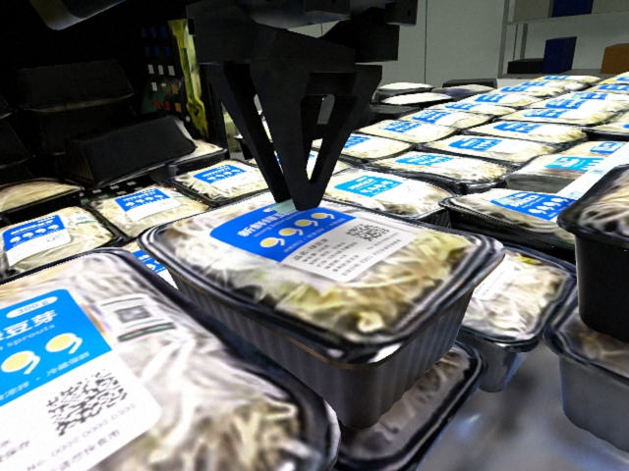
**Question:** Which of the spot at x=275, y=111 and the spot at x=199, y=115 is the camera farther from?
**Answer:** The spot at x=199, y=115.

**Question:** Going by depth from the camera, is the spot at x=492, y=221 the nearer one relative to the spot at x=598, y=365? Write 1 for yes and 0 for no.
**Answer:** 0

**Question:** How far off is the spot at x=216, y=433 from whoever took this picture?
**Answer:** About 10.6cm.

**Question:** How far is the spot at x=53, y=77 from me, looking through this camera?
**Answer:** About 67.8cm.

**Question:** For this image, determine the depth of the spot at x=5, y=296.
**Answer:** About 17.3cm.

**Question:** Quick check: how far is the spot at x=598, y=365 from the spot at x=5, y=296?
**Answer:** About 29.2cm.

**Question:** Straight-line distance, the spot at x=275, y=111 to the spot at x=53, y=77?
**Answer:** About 67.9cm.

